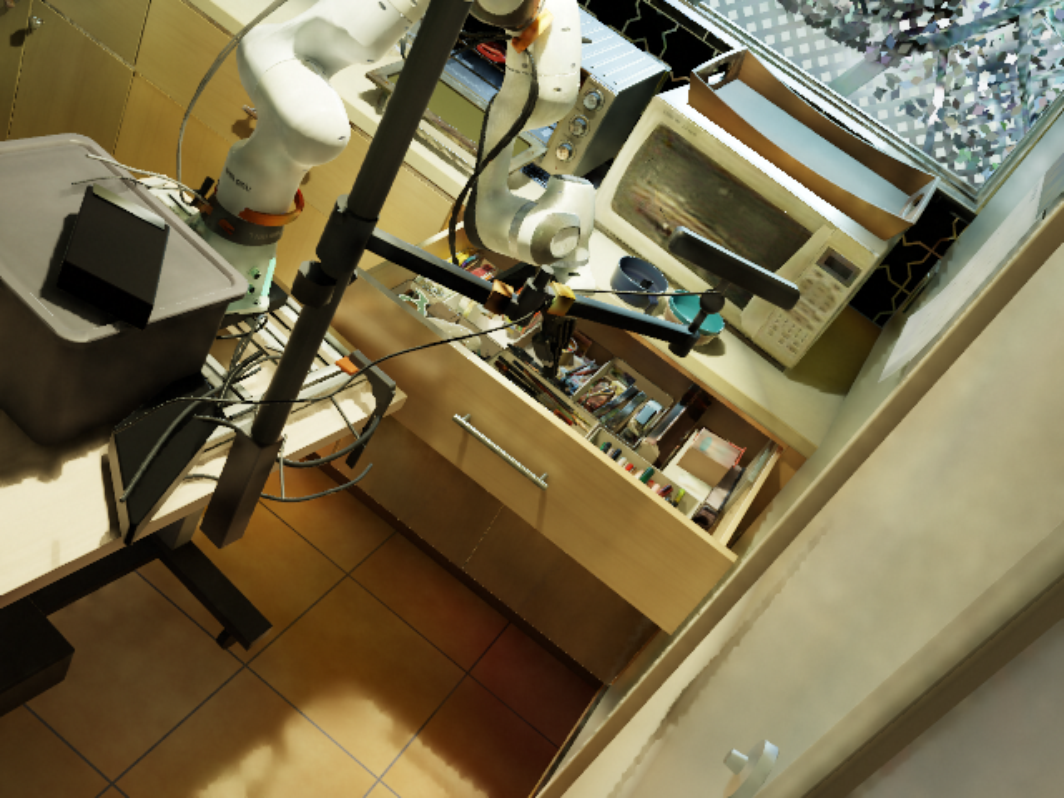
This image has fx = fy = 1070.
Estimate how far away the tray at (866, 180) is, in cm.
204.0
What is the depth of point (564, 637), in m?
2.417
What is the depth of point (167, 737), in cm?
200.4
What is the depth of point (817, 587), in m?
1.145
